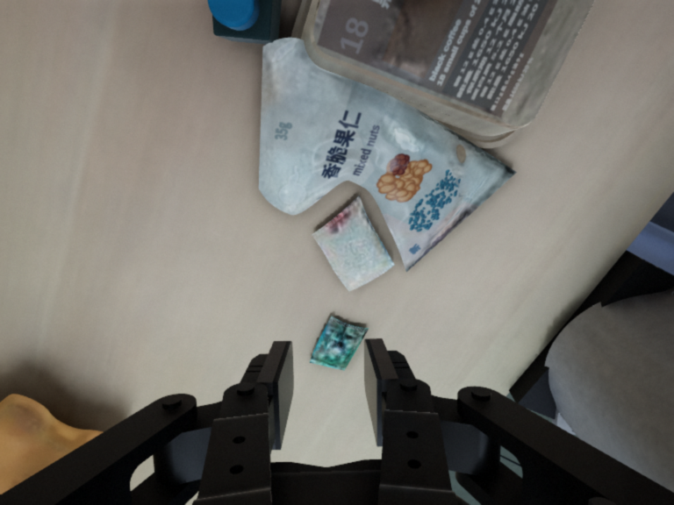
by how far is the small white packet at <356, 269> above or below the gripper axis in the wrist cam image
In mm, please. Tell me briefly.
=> Estimate: 3 mm up.
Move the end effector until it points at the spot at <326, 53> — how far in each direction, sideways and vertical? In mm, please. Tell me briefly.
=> The move is 1 mm left and 144 mm up.
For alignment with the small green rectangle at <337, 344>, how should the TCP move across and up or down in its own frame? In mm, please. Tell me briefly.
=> Go 7 mm right and 70 mm down.
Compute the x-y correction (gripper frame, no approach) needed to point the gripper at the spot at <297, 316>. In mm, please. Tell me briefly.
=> The gripper should go 29 mm left and 45 mm down.
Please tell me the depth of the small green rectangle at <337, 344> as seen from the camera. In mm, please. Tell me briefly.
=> I'd estimate 362 mm.
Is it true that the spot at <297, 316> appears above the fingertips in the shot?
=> Yes.
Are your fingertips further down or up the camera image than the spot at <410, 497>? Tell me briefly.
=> The fingertips are further up in the camera image.
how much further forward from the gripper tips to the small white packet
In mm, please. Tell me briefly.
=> About 181 mm, forward only.
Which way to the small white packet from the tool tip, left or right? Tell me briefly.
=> Looks like right.
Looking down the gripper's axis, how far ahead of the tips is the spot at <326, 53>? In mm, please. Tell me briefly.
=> The spot at <326, 53>: 97 mm.
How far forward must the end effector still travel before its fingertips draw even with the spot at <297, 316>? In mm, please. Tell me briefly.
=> That'd be 207 mm.
